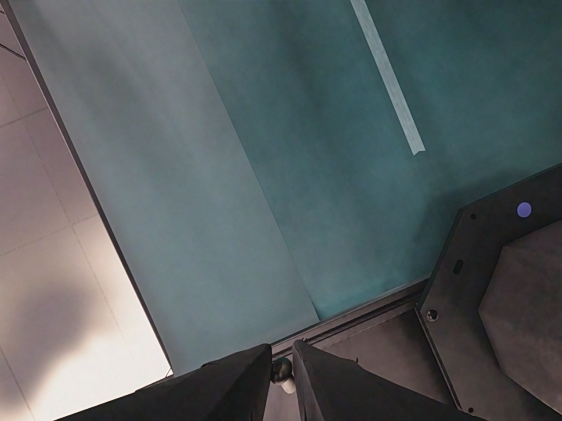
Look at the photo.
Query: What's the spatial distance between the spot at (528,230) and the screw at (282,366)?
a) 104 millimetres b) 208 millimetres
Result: b
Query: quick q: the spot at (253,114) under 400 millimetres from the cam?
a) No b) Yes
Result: b
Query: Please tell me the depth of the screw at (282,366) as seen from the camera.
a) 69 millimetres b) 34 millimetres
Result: a
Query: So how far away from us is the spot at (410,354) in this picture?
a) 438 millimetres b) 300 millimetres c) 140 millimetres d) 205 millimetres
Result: d
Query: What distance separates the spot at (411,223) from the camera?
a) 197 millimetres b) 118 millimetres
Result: a
